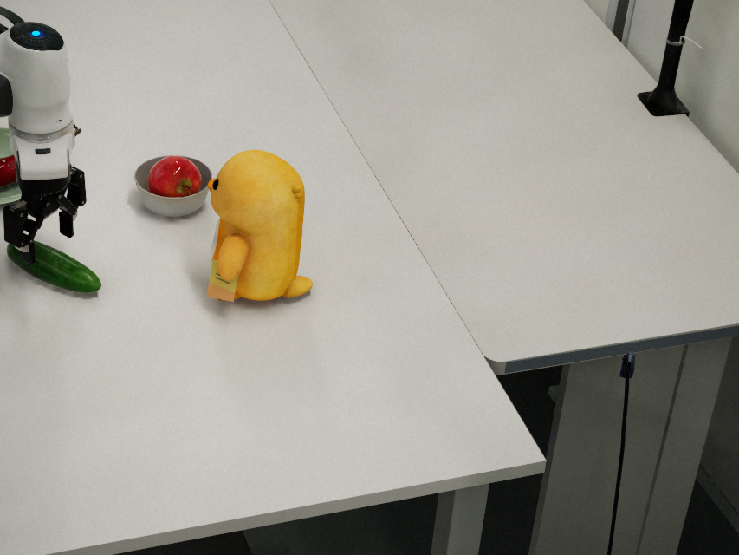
- Estimate how far the yellow plush toy near (x=267, y=220) lies from the red apple near (x=184, y=178) in the physical scene. No need to be exact.
- about 0.3 m
- width check, the yellow plush toy vs 0.29 m: is it wider
Yes or no?
- no
- What is the true length of the yellow plush toy, not its size in pixels? No need to be exact.
- about 0.2 m
